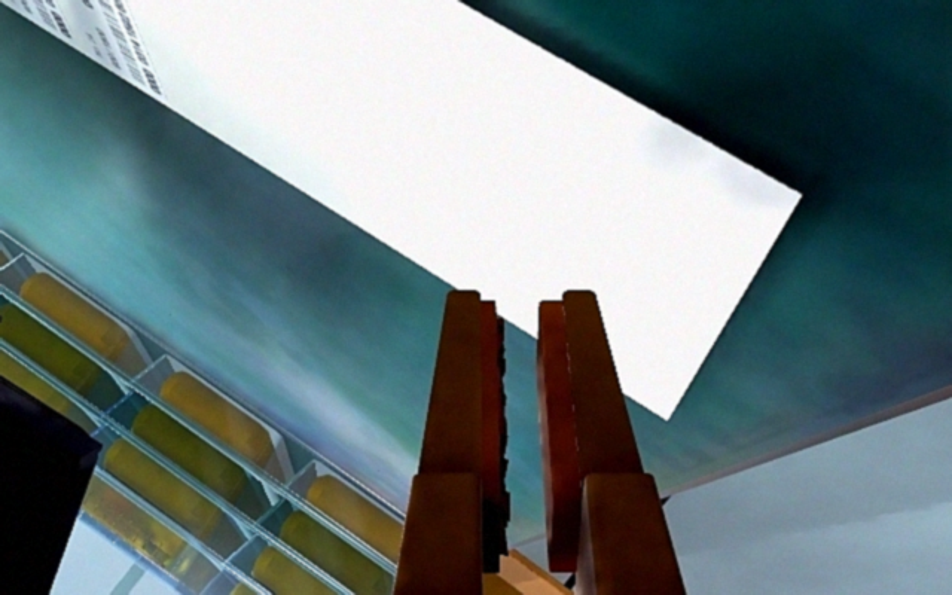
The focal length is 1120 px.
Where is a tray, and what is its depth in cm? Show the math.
Position in the image: (264, 438)
Edge pixels: (186, 414), (212, 377)
Apparent size = √((212 - 186)² + (414 - 377)²) = 45 px
Actual size ≈ 2.2 cm
Distance from the camera = focal length · actual size / apparent size = 1120 · 2.2 / 45 = 54.8 cm
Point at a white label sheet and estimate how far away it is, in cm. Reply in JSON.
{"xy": [433, 179], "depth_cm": 20.3}
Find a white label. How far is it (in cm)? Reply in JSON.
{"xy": [104, 39], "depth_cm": 24.6}
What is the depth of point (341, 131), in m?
0.210
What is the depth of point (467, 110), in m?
0.175
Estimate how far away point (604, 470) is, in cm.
11.9
